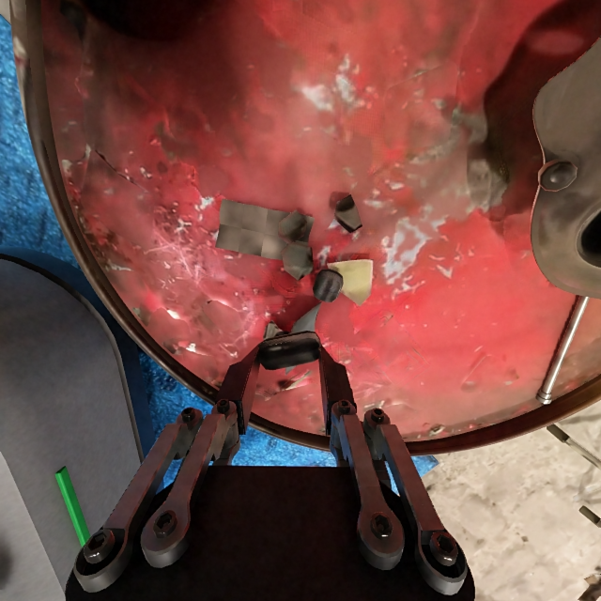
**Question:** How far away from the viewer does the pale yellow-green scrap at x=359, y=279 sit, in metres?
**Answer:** Its depth is about 0.202 m.

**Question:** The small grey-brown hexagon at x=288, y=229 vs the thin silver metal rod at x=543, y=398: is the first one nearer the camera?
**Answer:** yes

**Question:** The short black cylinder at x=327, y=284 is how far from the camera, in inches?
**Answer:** Depth: 7.5 in.

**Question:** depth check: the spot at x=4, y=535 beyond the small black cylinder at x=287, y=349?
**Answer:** yes

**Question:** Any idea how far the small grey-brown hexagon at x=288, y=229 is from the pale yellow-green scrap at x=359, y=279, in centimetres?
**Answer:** Somewhere around 6.7 cm.

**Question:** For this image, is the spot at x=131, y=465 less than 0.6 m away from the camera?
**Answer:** yes

